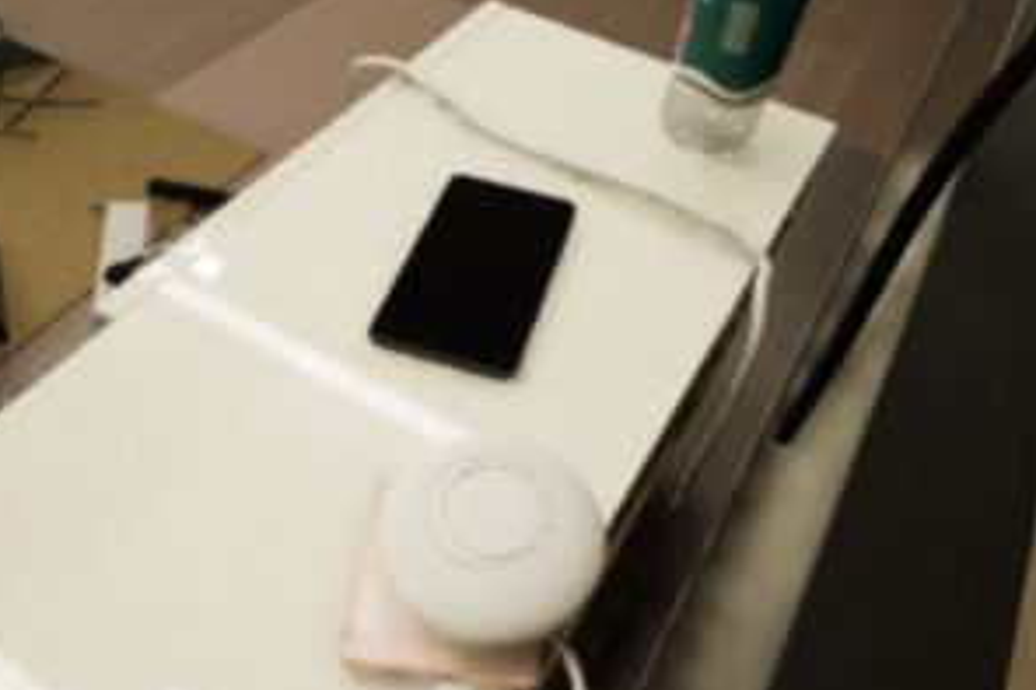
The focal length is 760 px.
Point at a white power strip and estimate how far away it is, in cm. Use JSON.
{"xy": [124, 246], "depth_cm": 101.8}
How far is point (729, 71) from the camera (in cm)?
48.2
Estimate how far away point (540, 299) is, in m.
0.440
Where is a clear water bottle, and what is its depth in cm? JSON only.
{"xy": [729, 54], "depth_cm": 47.4}
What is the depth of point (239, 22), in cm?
142.9
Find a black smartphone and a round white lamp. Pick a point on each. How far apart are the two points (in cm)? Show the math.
Black smartphone: at (453, 274), depth ≈ 44.7 cm
Round white lamp: at (505, 551), depth ≈ 28.1 cm
Gap across the image ≈ 13.9 cm
Depth gap = 44.7 − 28.1 = 16.6 cm
Total distance = √(gap across the image² + depth gap²) = √(13.9² + 16.6²) = 21.7 cm
